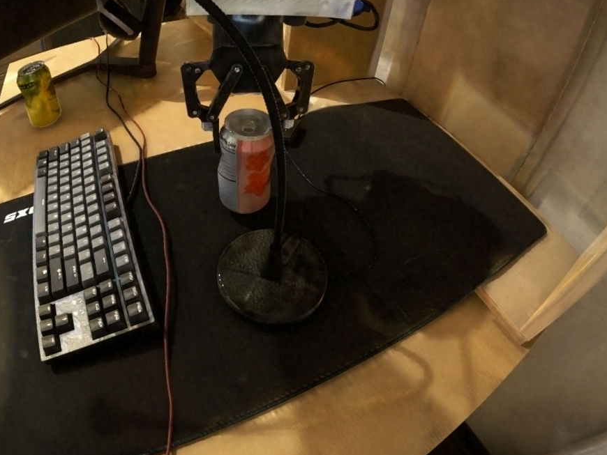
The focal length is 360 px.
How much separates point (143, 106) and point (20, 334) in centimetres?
46.7

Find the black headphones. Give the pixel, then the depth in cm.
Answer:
[122,31], 55.5 cm

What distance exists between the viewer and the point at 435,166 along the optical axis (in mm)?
566

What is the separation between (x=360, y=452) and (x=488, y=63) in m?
0.608

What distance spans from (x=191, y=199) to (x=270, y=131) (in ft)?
0.537

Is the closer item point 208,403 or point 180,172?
point 208,403

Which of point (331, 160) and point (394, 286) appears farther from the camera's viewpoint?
point (331, 160)

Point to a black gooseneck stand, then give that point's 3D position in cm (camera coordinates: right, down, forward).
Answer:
[285, 265], at (-1.9, 4.2, 39.3)

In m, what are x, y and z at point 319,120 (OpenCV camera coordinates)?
(0.029, -0.184, 0.607)

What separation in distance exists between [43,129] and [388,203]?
62.6 cm

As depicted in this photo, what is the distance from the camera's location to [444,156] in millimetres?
594

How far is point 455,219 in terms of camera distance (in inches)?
19.04

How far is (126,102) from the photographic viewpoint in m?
0.619

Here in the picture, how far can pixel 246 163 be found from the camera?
380 mm

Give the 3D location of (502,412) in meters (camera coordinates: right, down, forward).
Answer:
(0.534, 0.490, 0.779)

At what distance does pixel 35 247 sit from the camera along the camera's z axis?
1.175 feet

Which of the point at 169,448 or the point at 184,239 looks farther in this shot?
the point at 184,239

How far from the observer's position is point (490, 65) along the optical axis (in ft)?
1.728

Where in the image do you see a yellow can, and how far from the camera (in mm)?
(30,86), 469 mm

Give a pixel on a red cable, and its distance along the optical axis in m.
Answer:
[171, 431], 0.276 m

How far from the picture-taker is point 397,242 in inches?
18.28
